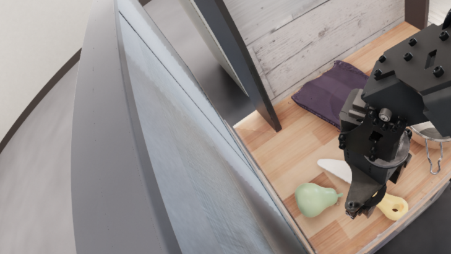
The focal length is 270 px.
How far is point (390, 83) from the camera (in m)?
0.115
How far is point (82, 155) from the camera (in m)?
0.157
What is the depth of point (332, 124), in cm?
35.3
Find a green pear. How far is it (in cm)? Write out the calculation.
Pixel: (314, 197)
Edge pixels: (308, 182), (325, 208)
Size in the image = √((325 − 308)² + (208 − 182)²) = 31 px
Real size ≈ 3.5 cm
Distance from the camera = focal length × real size / size in the image = 270 × 3.5 / 31 = 30.5 cm
